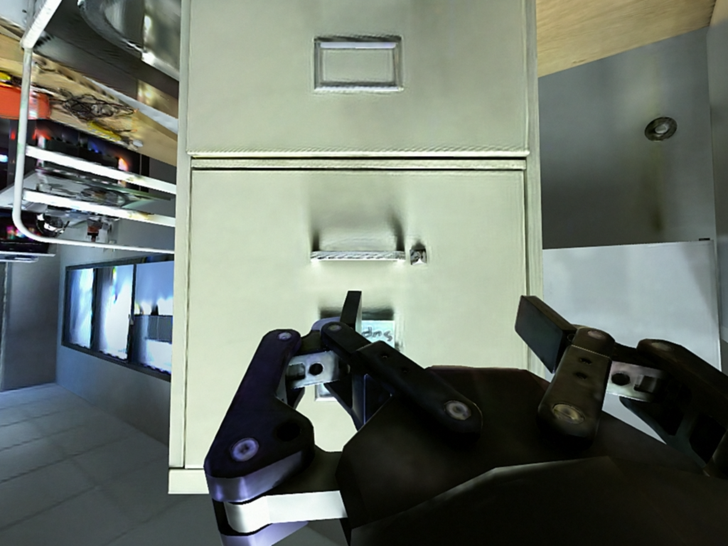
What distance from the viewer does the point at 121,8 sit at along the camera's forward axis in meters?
0.679

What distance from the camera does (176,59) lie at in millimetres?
784

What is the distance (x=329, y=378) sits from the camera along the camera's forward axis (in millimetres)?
115

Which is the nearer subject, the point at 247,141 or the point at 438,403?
the point at 438,403

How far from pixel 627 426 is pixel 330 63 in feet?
1.164

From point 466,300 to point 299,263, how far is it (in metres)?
0.176

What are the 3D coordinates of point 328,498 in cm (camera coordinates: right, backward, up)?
(-0.8, -6.6, -5.1)

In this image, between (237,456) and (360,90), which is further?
(360,90)

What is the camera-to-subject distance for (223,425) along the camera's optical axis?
7.2 cm

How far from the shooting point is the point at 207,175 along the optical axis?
0.306m

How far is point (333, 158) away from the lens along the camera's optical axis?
1.021ft

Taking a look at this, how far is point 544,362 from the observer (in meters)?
0.131

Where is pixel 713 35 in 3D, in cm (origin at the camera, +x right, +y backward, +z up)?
(72.3, -60.9, 49.1)

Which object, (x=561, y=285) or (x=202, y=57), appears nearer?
(x=202, y=57)

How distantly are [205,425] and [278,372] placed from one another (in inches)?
10.76

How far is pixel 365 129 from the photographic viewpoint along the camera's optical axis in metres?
0.299

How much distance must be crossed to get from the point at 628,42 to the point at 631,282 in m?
0.561
